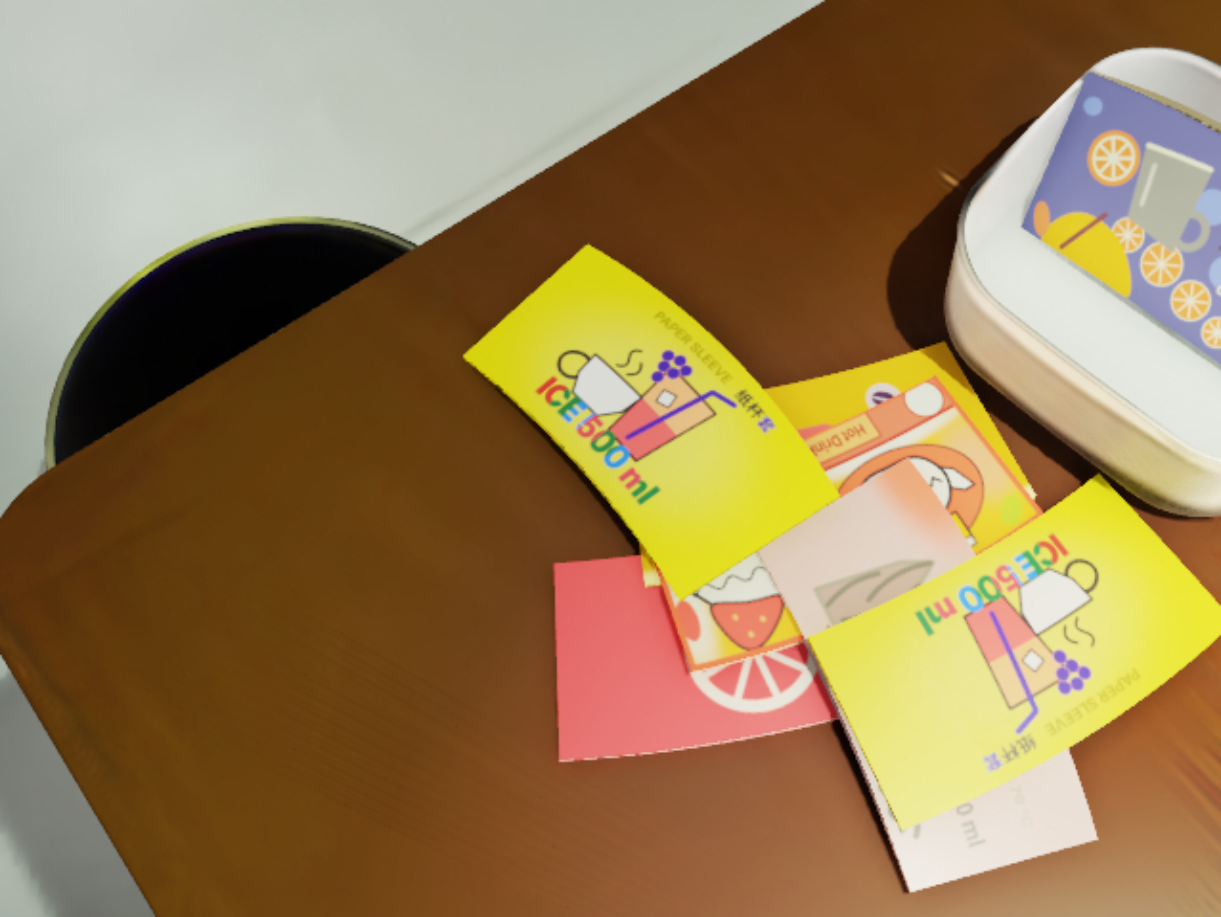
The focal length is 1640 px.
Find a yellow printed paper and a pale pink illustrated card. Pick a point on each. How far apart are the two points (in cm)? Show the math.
Yellow printed paper: pixel (923, 678), depth ≈ 46.4 cm
Pale pink illustrated card: pixel (864, 533), depth ≈ 48.7 cm
Difference across the image ≈ 4.1 cm
Depth difference = 48.7 − 46.4 = 2.3 cm
Distance = √(difference across the image² + depth difference²) = √(4.1² + 2.3²) = 4.7 cm
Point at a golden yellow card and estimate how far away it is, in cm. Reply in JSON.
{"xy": [812, 408], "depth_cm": 51.2}
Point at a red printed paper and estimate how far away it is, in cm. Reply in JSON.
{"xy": [605, 623], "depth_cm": 47.9}
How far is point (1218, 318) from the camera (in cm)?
51.8
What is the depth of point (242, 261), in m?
0.962
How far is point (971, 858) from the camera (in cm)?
44.8
